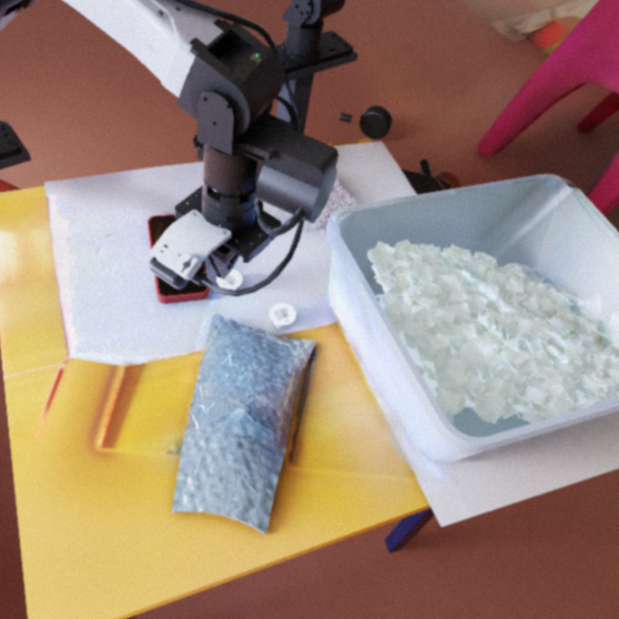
The tub at <549, 342> or the pink plastic stool at <615, 51>, farther from camera?
[A] the tub
[B] the pink plastic stool
Answer:
[B] the pink plastic stool
How far away from the viewer does point <206, 327> sit?
[A] 71.5 centimeters
[B] 45.4 centimeters
Answer:
[A] 71.5 centimeters
Is point <346, 445> further back in the scene than point <301, 267>?
[A] No
[B] Yes
Answer:
[A] No
What's the straight distance from the pink plastic stool at <615, 51> over to point <346, 445>?
[A] 126.8 centimeters
[B] 43.5 centimeters
[C] 88.8 centimeters
[D] 62.2 centimeters
Answer:
[A] 126.8 centimeters
Give me the depth of point <60, 393>.
[A] 289.5 centimeters
[B] 30.0 centimeters
[C] 135.9 centimeters
[D] 63.8 centimeters
Answer:
[D] 63.8 centimeters
Given 90 centimeters, is the grey plastic bag at <245, 418> nearer the camera than that?
[A] Yes
[B] No
Answer:
[A] Yes
